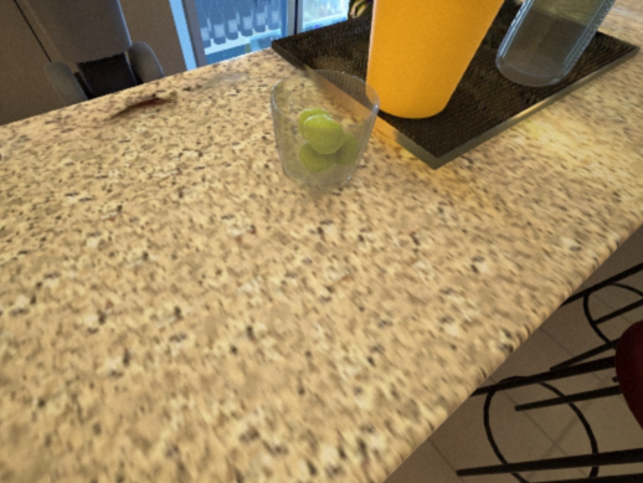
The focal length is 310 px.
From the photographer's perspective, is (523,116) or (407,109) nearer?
(407,109)

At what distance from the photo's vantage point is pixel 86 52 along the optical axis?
764 millimetres

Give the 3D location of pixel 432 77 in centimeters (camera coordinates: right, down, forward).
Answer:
(10.2, -15.1, 31.8)

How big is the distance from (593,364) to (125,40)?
137.6 cm

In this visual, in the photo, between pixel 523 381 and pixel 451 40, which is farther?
pixel 523 381

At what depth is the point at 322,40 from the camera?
0.463m

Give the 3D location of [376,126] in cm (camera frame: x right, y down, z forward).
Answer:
(5.7, -12.3, 36.1)

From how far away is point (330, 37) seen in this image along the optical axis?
0.468m

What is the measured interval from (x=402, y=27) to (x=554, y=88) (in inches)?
10.36

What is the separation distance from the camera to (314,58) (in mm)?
426

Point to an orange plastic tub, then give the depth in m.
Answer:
(409,55), 0.305 m

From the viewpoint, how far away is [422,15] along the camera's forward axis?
10.98 inches

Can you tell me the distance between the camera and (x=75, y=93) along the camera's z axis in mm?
807

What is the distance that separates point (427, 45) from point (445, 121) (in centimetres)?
8.8

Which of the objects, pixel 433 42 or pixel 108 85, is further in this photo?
pixel 108 85

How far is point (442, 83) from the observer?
32.7 cm

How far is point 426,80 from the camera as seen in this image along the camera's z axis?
0.320 m

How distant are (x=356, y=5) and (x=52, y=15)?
667 mm
